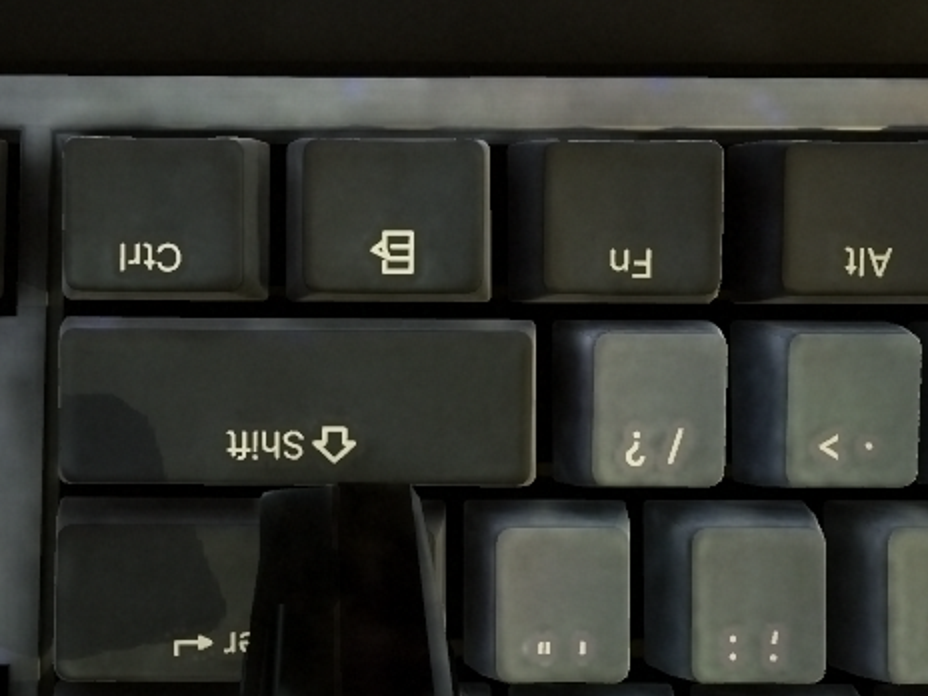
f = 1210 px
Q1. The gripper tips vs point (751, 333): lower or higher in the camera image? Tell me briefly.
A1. The gripper tips are lower in the camera image.

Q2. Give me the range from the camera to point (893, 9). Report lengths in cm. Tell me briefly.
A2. Point (893, 9) lies at roughly 14.8 cm from the camera.

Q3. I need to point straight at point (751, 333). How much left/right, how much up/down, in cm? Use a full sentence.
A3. Along its own axes, the gripper should go toward point (751, 333) by 4.2 cm to the right and 1.1 cm up.

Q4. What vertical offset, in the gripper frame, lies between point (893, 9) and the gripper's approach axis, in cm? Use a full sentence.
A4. In the gripper frame, the vertical correction needed to align with point (893, 9) is 4.0 cm up.

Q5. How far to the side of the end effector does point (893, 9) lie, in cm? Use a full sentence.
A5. I need to move sideways to line up with point (893, 9), and the move is 6.8 cm to the right.

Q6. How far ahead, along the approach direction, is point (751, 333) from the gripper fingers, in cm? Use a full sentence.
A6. Looking down the gripper's axis, the fingertips are behind point (751, 333) by 3.0 cm.

